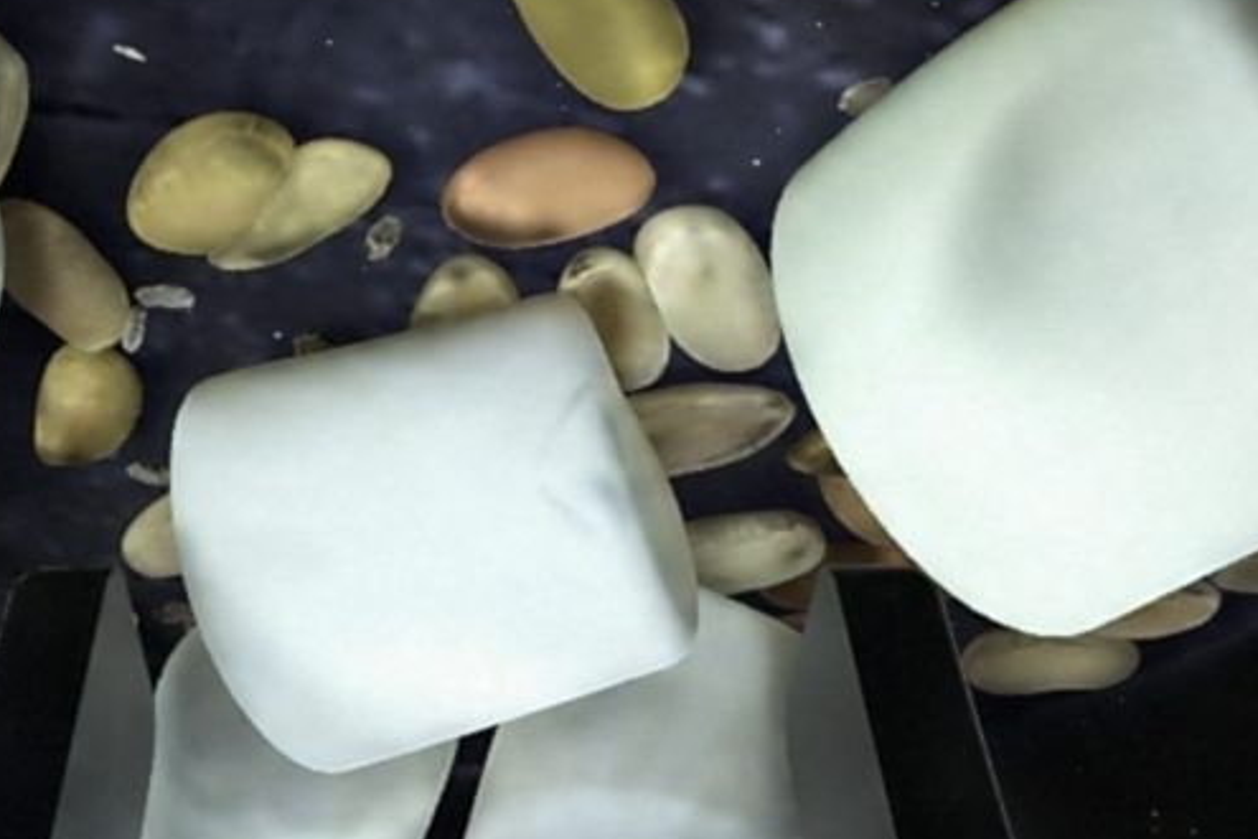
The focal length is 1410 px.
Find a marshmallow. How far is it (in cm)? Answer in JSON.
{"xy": [555, 535], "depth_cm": 9.0}
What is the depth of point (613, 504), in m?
0.09
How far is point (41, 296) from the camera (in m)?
0.11
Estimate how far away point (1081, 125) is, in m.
0.07
